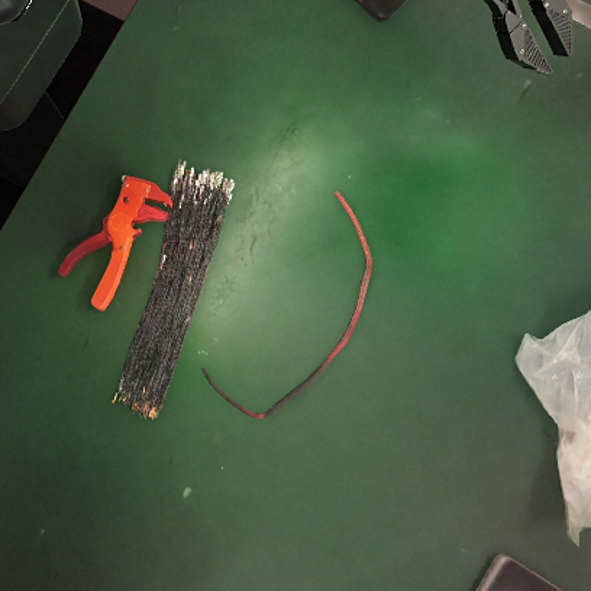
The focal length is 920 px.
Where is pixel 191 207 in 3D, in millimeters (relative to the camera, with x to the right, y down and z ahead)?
(-131, -111, 1158)

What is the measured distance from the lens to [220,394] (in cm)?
113.6

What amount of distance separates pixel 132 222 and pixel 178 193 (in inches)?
2.74

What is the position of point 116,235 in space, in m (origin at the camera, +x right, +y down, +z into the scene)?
(-0.223, -0.075, 1.142)

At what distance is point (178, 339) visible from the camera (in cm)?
114.3

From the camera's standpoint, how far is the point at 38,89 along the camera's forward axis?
1.010 meters

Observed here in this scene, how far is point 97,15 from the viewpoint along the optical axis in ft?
5.488

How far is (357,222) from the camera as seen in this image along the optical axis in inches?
46.11

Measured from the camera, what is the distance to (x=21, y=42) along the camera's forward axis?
836mm

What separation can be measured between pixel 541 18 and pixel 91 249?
1.977 ft

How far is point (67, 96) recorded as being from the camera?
5.413 feet

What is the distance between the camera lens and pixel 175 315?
114.1cm

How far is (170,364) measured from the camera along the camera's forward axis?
1.135 metres

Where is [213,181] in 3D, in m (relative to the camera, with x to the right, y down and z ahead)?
(-0.104, -0.144, 1.163)
